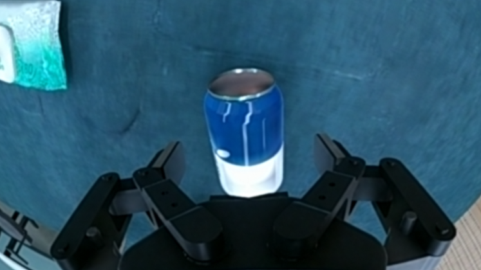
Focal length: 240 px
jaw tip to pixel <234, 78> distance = 64 mm
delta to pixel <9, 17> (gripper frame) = Left: 223 mm, up: 115 mm, forward: 5 mm
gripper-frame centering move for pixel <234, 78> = Left: 11 mm, up: 39 mm
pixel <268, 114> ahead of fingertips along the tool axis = 18 mm
